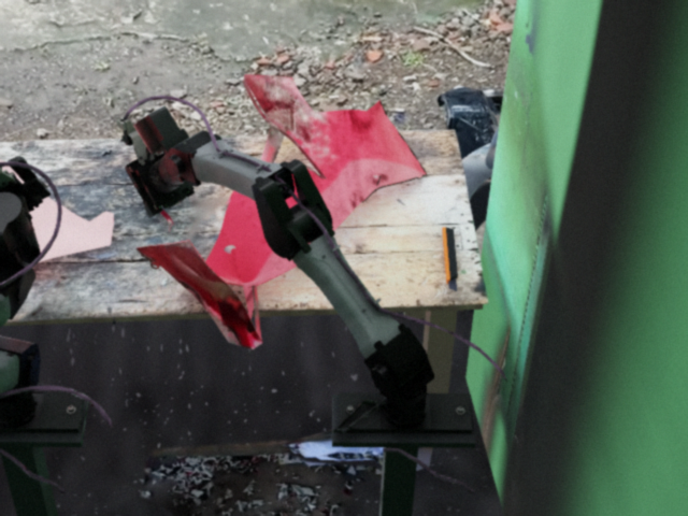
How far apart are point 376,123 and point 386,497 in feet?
2.321

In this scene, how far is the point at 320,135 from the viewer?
2.537 m

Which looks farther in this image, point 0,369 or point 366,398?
point 366,398

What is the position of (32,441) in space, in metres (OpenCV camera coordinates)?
(-0.487, 0.287, 2.150)

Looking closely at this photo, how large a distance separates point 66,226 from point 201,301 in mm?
331

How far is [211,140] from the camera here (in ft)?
7.378

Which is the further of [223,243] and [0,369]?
[223,243]

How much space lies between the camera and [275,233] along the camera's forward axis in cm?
211.6

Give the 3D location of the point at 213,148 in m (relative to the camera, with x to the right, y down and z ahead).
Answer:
(-0.212, -0.177, 2.224)

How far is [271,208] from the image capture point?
2088 mm

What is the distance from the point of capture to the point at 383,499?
2.308 metres

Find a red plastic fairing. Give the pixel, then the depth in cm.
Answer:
(385, 159), 254.4 cm

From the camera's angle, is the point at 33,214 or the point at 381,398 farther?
the point at 33,214

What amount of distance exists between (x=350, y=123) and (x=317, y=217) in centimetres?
46.3

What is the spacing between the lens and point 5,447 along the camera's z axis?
219.6 cm

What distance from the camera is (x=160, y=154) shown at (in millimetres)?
2423

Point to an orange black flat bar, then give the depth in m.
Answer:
[450, 242], 2.461 m

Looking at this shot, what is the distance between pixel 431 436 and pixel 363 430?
4.23 inches

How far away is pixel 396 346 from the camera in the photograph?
2.099 meters
